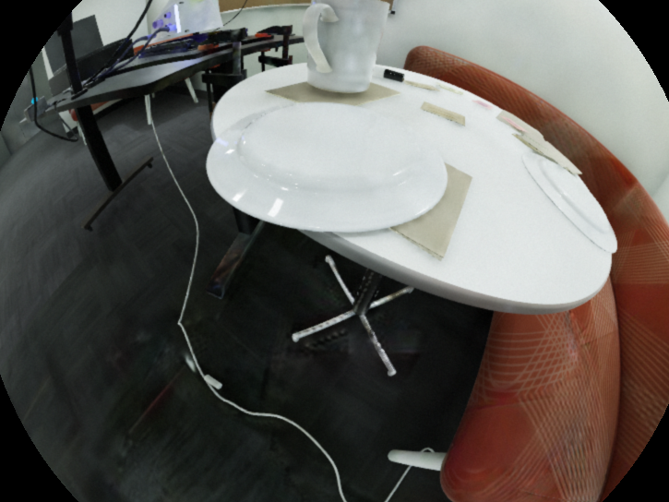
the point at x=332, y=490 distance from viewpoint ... 0.49 metres
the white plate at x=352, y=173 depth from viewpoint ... 0.14 metres
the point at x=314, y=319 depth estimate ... 0.83 metres
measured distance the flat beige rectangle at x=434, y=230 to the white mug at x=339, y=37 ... 0.23 metres
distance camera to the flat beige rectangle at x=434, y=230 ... 0.14 metres
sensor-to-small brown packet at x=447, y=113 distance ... 0.28 metres
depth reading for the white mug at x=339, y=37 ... 0.20 metres
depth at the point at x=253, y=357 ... 0.72 metres
